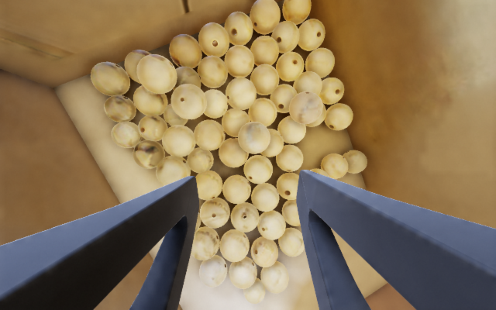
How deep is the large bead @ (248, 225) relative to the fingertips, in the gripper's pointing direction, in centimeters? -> 7.7 centimeters more.
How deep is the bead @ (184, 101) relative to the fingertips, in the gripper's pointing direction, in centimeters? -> 9.6 centimeters more.
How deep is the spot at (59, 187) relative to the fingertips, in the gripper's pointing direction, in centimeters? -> 4.8 centimeters more.
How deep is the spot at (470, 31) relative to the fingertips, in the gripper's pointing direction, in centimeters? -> 6.3 centimeters more.
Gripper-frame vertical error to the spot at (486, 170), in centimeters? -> Shift 2.0 centimeters down.
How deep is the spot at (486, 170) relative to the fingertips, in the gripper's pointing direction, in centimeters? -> 4.5 centimeters more.
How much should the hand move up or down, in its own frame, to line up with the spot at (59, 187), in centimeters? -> Move the gripper 3.4 centimeters down.
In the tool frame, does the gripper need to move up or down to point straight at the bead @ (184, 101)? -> It's up.
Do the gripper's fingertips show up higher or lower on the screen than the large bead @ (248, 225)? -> The gripper's fingertips are higher in the frame.
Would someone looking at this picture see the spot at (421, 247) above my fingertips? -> No.
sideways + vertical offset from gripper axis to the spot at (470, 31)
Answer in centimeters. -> Move the gripper 12.1 centimeters right and 5.7 centimeters up.
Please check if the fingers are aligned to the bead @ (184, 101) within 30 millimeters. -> no
